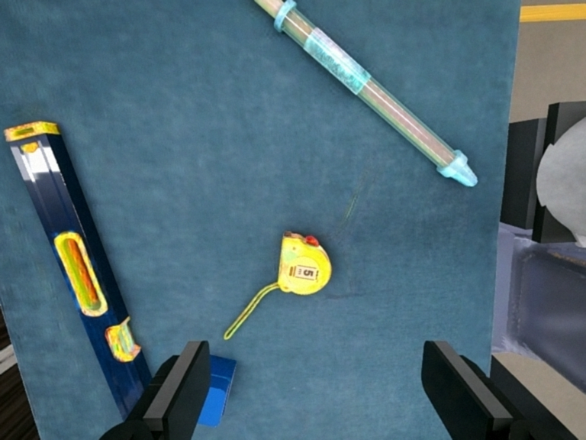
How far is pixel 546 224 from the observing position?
0.361m

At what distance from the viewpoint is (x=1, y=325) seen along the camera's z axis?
711 millimetres

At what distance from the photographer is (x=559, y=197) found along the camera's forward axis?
336 mm

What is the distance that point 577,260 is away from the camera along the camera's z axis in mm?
453

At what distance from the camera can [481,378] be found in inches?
3.76

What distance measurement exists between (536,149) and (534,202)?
0.067 metres

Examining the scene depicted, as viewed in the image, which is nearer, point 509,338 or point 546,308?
point 546,308

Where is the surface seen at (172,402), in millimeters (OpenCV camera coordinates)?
(-34, 52, 81)

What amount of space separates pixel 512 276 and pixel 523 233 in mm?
86

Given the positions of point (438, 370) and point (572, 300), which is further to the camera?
point (572, 300)

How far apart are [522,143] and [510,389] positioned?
1.620 feet

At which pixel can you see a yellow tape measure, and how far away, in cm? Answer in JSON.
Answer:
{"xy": [295, 269], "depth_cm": 35.2}

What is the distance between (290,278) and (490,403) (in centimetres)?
28.1

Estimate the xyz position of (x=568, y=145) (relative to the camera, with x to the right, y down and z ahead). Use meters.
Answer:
(0.315, -0.085, 0.327)

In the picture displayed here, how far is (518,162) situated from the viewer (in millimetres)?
384

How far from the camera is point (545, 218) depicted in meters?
0.360

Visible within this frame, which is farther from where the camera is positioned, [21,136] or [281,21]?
[21,136]

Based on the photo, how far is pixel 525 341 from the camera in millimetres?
545
